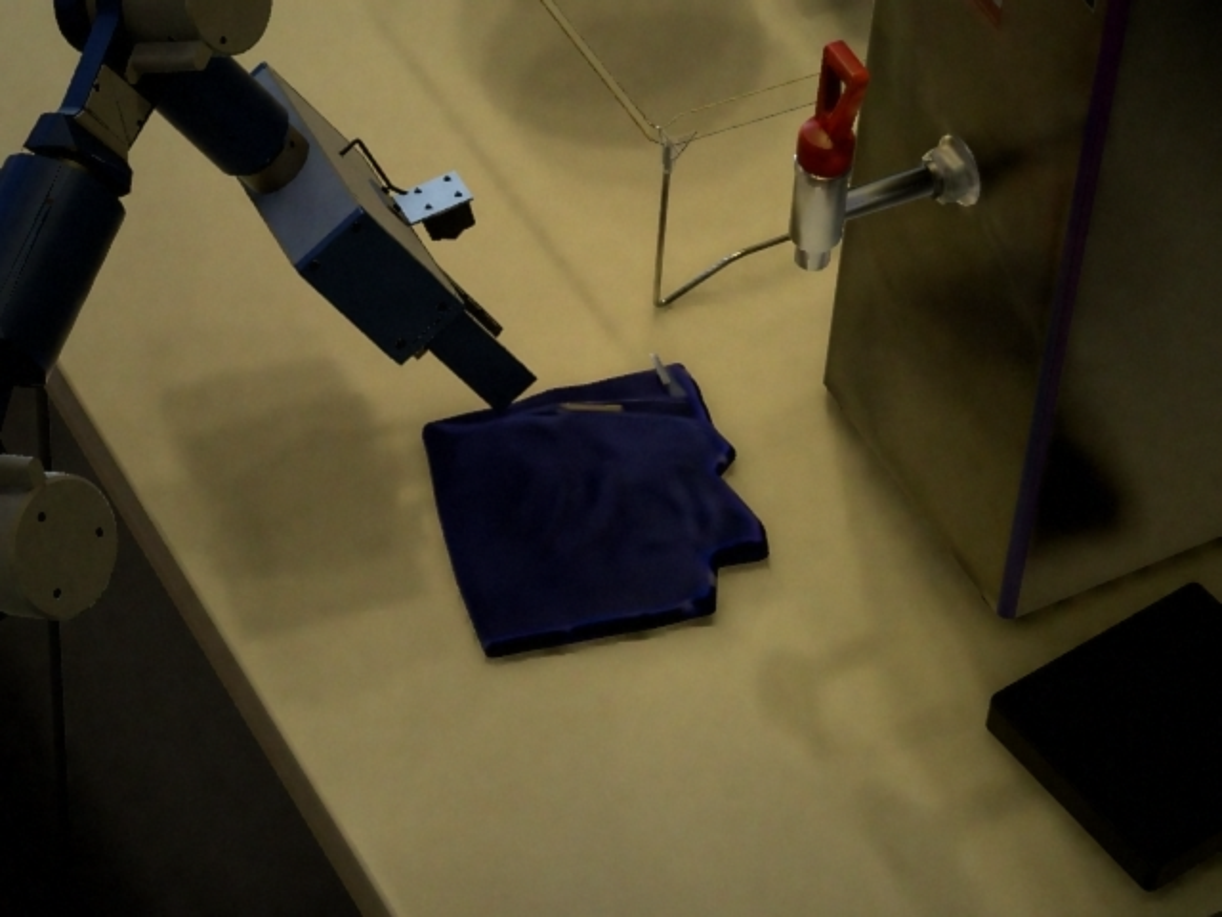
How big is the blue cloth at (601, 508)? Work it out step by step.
Actual span ≈ 15.5 cm
Edges: (449, 556), (727, 469)
Apparent span = √((727 - 449)² + (556 - 469)²) = 291 px
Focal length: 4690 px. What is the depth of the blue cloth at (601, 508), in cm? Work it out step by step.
Distance from the camera = focal length × actual span / apparent span = 4690 × 15.5 / 291 = 249.8 cm
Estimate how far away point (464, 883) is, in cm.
222.9
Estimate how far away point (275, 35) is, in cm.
260.8
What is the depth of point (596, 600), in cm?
233.4
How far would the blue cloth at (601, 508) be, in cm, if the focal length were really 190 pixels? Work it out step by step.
Distance from the camera = focal length × actual span / apparent span = 190 × 15.5 / 291 = 10.1 cm
